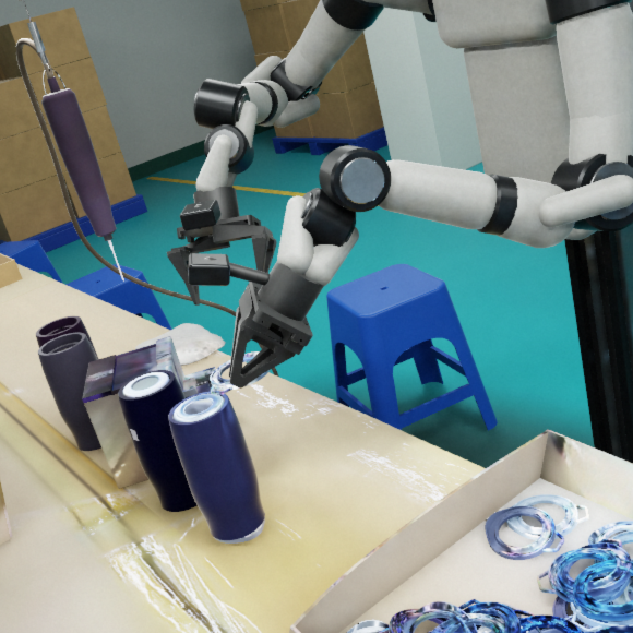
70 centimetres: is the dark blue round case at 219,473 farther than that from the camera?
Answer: Yes.
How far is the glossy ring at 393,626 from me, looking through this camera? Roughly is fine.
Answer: 77 centimetres.
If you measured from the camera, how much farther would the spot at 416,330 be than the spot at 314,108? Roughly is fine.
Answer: 92 centimetres.
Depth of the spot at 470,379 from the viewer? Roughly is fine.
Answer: 237 centimetres.
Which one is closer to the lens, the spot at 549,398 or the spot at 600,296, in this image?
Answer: The spot at 600,296.
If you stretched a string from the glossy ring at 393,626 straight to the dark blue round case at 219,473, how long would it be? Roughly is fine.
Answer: 27 centimetres.
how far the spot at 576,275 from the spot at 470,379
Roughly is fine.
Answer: 107 centimetres.
